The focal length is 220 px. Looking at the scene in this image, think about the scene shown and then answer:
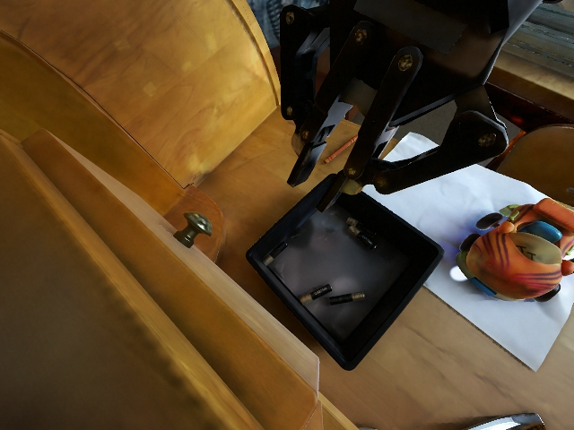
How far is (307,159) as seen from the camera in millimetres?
157

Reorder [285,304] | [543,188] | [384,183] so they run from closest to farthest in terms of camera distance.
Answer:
[384,183], [285,304], [543,188]

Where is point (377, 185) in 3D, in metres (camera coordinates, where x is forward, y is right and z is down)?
(0.131, 0.053, -0.017)

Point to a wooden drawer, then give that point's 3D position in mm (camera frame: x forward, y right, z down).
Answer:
(214, 320), at (74, -24, 35)

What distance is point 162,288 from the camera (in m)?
0.08

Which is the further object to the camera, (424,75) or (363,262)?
(363,262)

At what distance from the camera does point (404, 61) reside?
0.10 metres

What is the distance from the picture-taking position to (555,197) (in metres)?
0.38

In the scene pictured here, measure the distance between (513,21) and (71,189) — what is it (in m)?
0.20

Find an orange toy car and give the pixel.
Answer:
(521, 253)

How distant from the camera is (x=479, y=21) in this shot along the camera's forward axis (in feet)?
0.27

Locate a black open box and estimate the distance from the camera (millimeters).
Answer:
(404,273), 285 millimeters

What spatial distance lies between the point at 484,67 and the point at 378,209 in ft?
0.68

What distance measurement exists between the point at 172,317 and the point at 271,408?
4.2cm

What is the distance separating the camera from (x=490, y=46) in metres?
0.09

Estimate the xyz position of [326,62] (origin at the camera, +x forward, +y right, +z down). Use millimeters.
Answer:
(1183, 213, -816)

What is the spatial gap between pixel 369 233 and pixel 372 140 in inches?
8.30

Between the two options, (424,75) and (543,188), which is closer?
(424,75)

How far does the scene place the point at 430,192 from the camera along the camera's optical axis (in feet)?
1.11

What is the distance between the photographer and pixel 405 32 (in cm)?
9.6
